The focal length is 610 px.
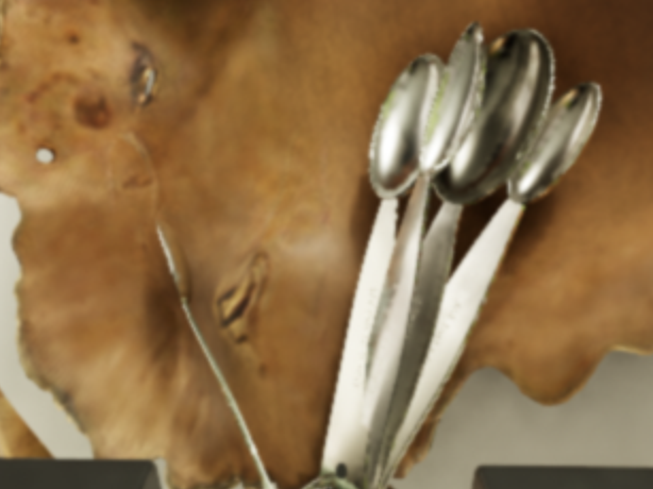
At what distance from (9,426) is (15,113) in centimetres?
16.6

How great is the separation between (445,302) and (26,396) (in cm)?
23.6

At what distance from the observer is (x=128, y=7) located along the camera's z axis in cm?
22.1

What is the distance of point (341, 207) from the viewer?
0.193 meters

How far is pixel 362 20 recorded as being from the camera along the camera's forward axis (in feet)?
0.652

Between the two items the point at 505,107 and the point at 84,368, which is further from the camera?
the point at 84,368

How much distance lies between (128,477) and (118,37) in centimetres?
20.5

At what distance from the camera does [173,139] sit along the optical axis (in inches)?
8.69

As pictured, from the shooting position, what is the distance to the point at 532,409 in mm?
188

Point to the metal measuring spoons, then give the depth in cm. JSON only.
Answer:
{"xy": [424, 117], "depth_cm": 18.2}

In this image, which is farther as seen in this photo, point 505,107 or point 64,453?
point 64,453

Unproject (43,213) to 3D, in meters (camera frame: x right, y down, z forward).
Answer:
(-0.102, -0.012, 0.220)

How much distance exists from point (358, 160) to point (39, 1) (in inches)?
5.33

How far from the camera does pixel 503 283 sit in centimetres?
15.9

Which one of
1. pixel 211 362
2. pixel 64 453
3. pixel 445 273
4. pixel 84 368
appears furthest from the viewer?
pixel 64 453

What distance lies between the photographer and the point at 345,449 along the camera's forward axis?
15.1 cm

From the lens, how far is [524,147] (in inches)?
6.06

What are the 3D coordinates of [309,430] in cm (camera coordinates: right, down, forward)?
(-0.5, 5.0, 17.4)
